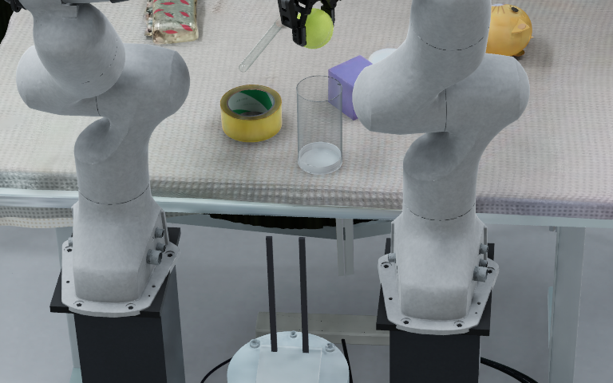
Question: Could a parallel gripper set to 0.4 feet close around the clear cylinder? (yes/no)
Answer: yes

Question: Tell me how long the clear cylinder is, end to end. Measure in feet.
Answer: 0.5 feet

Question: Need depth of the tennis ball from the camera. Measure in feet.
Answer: 10.8 feet

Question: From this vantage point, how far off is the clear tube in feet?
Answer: 12.1 feet

